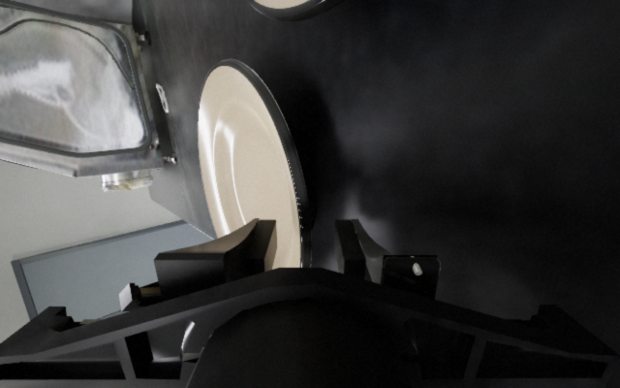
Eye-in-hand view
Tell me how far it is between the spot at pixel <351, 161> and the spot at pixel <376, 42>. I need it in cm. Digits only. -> 7.4
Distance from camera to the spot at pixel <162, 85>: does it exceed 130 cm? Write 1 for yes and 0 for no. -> 0
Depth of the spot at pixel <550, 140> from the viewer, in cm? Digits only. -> 9.6
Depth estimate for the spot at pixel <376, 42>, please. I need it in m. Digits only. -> 0.147
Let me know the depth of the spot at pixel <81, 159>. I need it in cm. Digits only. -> 65.3
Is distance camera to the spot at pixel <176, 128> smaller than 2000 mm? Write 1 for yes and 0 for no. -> 1
